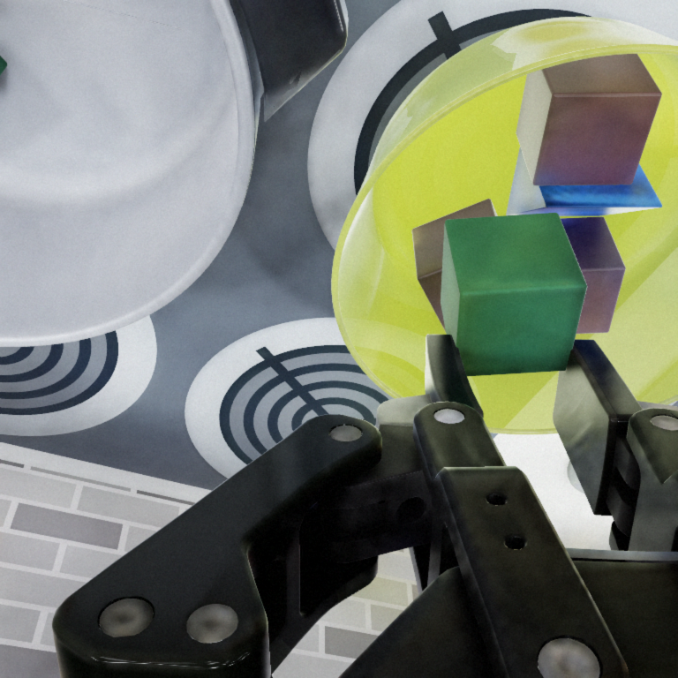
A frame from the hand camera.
Say the depth of the green block at <512, 295>. -> It's 147 millimeters away.
Depth check: which is nearer the camera, the point at <357, 562> or the point at <621, 136>? -> Going with the point at <357, 562>.
Out of the point at <313, 35> and the point at <139, 562>, which is closer in? -> Going with the point at <139, 562>.
Could you estimate how much farther the point at <157, 102> is from the camera than the point at <553, 95>? -> The point at <157, 102> sits 27 millimeters further back.
what is distance of the point at <293, 629> to the camera -> The camera is 109 millimeters from the point at <293, 629>.
Measure how far the point at <357, 562> and the green block at <512, 295> are from each other. -> I get 60 millimeters.
Estimate the distance that separates the point at <293, 629> and the point at <313, 35>. -> I'd say 97 millimeters.
